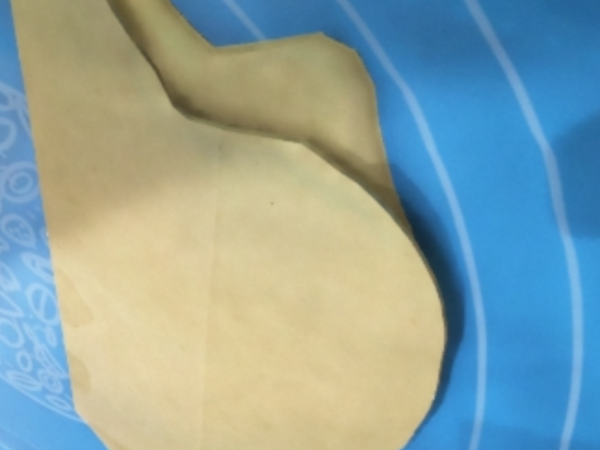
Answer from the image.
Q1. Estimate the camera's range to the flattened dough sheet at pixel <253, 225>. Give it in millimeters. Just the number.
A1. 114

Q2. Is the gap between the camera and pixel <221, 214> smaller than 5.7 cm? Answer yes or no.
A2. No.

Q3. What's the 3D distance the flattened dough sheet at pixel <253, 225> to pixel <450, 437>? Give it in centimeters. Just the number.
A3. 4.8

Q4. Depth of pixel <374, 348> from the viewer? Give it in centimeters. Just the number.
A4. 11.8

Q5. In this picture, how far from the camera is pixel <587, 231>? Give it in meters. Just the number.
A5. 0.096

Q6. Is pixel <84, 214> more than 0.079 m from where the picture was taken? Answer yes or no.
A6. Yes.

